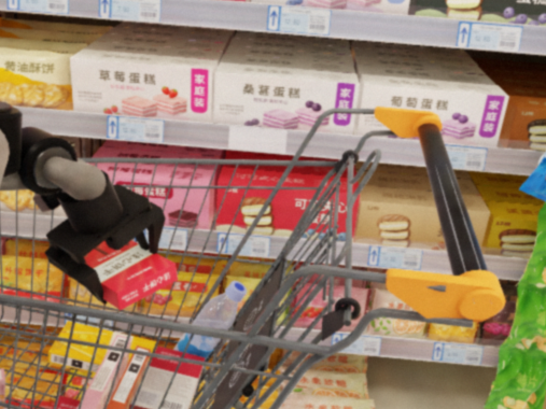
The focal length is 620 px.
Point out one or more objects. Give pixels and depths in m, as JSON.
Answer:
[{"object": "mulberry cake box", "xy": [232, 85], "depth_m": 0.975}, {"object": "berry cake box", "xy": [185, 83], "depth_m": 0.978}, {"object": "gray wire shopping cart", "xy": [257, 323], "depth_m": 0.550}]

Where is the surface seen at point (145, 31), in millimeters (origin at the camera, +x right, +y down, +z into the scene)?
(-244, -332, 1176)

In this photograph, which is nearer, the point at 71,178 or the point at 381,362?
the point at 71,178

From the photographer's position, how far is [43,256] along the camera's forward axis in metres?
1.24

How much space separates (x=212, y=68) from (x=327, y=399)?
2.274 ft

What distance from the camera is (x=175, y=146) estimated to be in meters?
1.20

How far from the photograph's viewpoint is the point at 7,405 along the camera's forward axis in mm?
686

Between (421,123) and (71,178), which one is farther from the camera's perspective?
(421,123)

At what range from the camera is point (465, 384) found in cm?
141.7

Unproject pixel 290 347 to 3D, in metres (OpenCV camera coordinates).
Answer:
(0.015, 0.127, 0.551)

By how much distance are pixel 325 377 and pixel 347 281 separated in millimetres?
753

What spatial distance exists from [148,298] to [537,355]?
2.388ft

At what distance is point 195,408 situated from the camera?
615 mm

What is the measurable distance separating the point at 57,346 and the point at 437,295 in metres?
0.71

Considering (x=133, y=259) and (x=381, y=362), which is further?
(x=381, y=362)

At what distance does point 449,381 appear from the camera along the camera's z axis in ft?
4.67

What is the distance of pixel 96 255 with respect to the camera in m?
0.75

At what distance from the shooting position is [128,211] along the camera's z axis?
0.68 m
